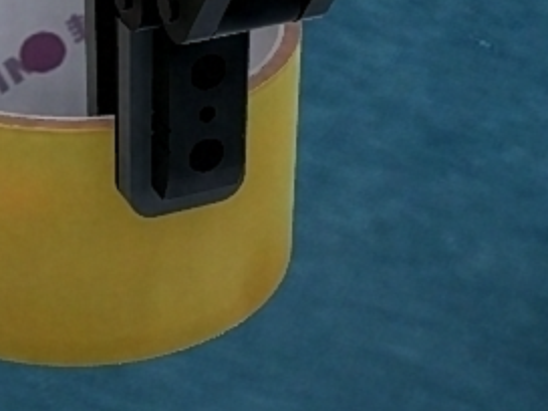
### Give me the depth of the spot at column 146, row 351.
35.3 centimetres.

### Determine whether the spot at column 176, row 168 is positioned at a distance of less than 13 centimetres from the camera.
No

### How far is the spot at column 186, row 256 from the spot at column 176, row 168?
That's roughly 3.3 centimetres.

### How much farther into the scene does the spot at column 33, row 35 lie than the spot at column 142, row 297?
It's 5.7 centimetres deeper.

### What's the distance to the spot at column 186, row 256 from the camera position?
Around 34.6 centimetres.

